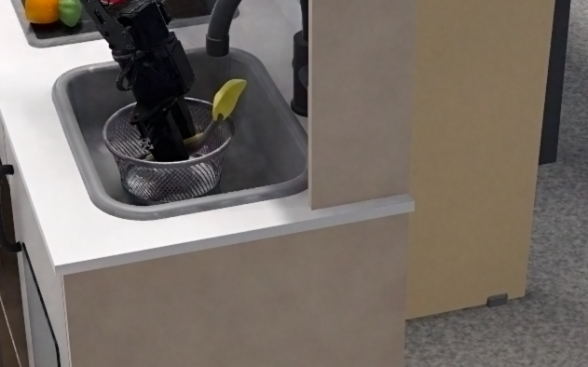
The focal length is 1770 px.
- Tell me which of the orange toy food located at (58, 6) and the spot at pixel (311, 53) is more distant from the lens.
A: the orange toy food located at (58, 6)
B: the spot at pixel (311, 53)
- A: the orange toy food located at (58, 6)
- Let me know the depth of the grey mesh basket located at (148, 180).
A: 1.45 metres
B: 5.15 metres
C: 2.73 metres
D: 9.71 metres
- A: 1.45 metres
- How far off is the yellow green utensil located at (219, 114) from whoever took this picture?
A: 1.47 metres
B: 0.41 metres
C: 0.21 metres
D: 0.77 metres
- A: 1.47 metres
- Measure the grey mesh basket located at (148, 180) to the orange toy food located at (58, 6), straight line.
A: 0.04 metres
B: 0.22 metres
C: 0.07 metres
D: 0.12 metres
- B: 0.22 metres
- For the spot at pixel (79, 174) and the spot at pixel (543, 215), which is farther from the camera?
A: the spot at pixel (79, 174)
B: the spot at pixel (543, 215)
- B: the spot at pixel (543, 215)
